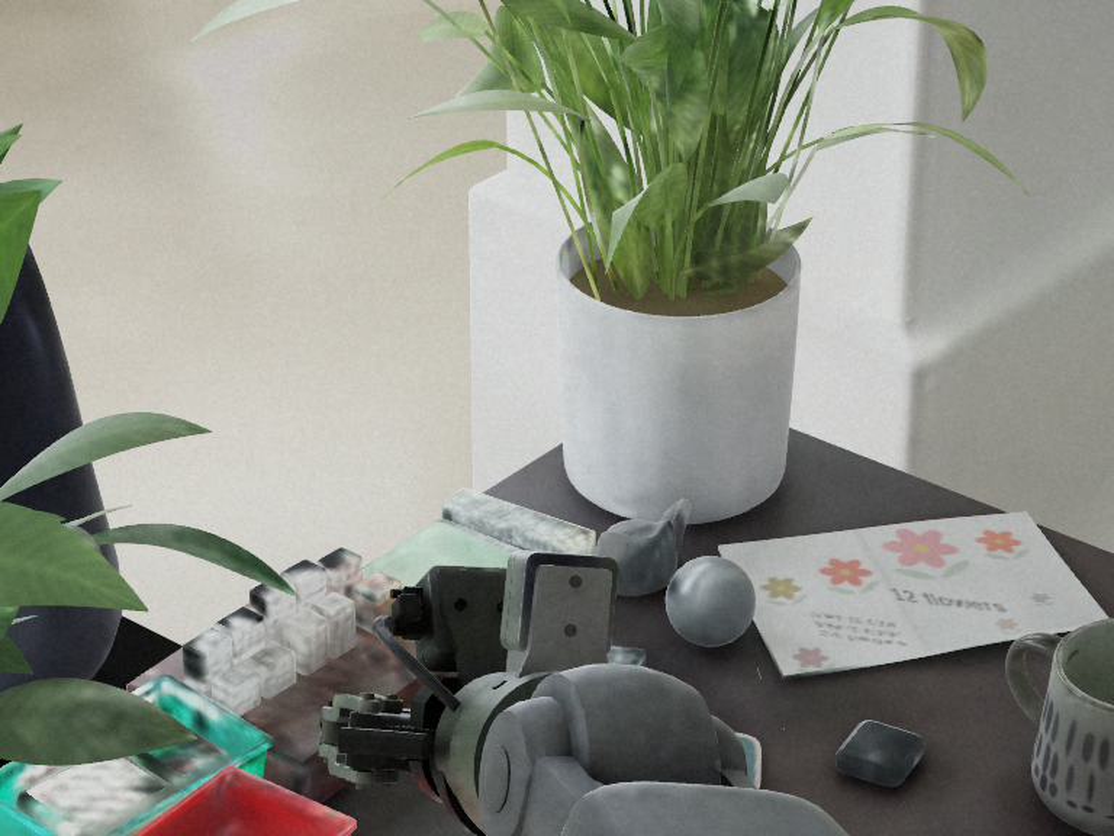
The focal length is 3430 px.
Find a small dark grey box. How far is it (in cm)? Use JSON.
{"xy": [876, 752], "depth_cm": 199.0}
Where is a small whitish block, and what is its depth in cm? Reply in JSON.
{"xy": [308, 649], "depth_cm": 200.0}
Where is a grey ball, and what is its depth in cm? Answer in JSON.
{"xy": [711, 616], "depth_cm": 207.4}
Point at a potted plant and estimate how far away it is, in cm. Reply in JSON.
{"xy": [646, 328], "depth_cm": 215.0}
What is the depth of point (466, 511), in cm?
219.9
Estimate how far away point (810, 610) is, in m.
2.134
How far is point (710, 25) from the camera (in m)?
2.213
